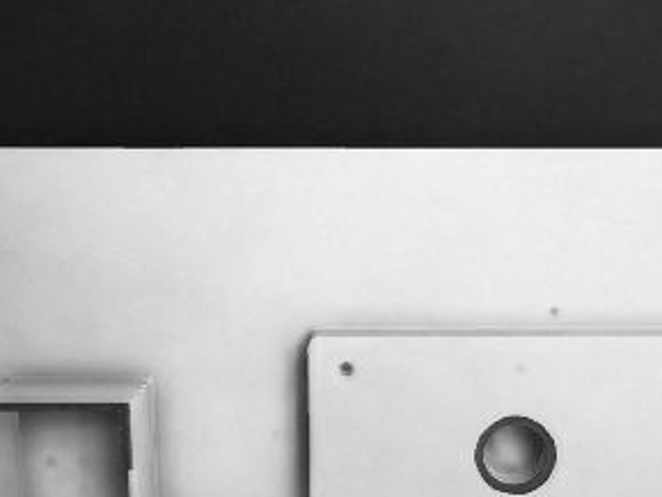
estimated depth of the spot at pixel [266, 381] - 249 mm
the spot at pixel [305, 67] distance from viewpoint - 242 mm
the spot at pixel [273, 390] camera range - 249 mm
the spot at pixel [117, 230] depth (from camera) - 246 mm
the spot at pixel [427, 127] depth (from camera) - 241 mm
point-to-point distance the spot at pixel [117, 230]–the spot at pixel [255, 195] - 38 mm
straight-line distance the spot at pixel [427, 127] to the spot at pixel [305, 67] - 36 mm
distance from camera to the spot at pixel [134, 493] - 238 mm
